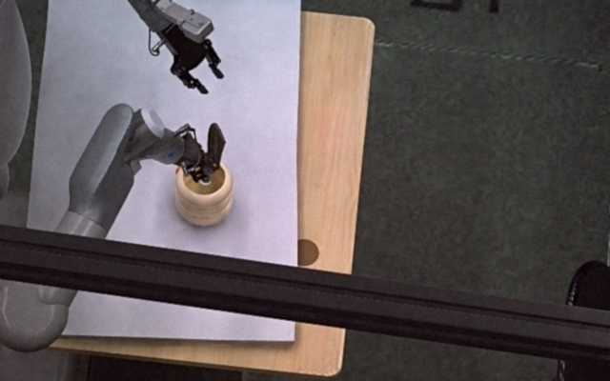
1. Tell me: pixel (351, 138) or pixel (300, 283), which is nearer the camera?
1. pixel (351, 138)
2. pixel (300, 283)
2
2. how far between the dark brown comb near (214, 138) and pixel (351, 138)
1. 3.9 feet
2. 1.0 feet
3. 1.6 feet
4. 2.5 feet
3
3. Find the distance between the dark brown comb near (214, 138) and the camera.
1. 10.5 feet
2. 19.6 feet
1
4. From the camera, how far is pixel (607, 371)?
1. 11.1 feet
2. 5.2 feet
1
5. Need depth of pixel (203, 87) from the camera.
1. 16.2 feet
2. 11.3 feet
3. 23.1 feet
2
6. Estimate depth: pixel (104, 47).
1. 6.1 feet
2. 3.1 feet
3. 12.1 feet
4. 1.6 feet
3
